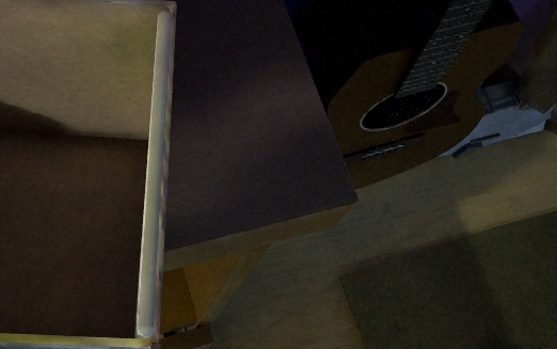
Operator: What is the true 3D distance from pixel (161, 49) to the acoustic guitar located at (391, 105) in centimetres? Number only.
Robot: 114.0
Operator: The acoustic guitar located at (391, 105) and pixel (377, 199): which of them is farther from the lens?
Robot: pixel (377, 199)
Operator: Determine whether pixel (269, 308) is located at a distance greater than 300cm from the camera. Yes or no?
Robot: no
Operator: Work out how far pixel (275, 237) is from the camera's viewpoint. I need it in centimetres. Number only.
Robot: 26.3
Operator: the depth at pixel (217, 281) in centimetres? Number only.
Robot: 45.9
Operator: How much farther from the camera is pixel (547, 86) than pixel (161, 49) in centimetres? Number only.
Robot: 113.6
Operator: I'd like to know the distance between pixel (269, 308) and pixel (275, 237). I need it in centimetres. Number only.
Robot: 149.6
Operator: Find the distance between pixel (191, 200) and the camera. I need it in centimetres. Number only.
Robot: 23.7
